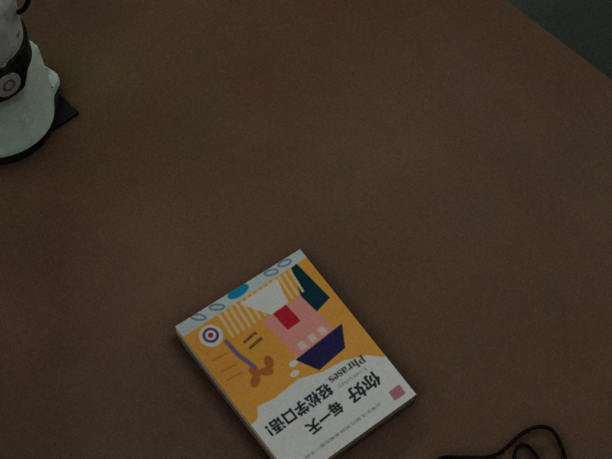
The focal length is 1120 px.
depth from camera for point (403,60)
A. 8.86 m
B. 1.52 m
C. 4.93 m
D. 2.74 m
B
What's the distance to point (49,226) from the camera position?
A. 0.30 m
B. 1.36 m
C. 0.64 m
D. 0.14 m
B
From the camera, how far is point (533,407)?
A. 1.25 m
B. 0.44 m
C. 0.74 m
A
